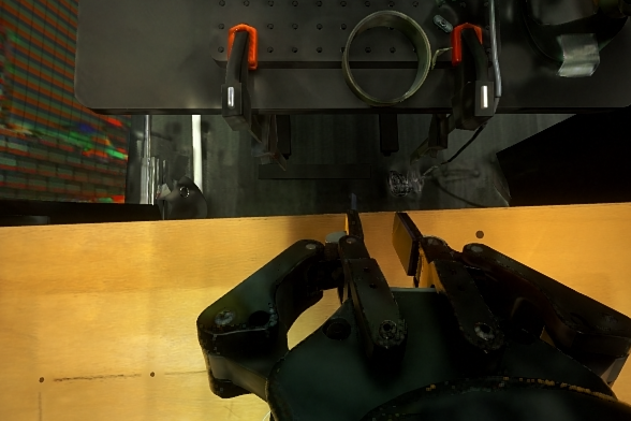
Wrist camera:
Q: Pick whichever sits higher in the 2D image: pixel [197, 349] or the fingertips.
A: The fingertips.
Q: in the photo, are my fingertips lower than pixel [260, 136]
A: Yep.
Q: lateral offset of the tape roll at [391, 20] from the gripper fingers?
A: 3.3 cm to the right.
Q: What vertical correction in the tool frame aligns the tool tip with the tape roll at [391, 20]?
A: 14.6 cm up.
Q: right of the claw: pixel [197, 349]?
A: Nope.
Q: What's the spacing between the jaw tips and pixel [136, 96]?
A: 29.6 cm.
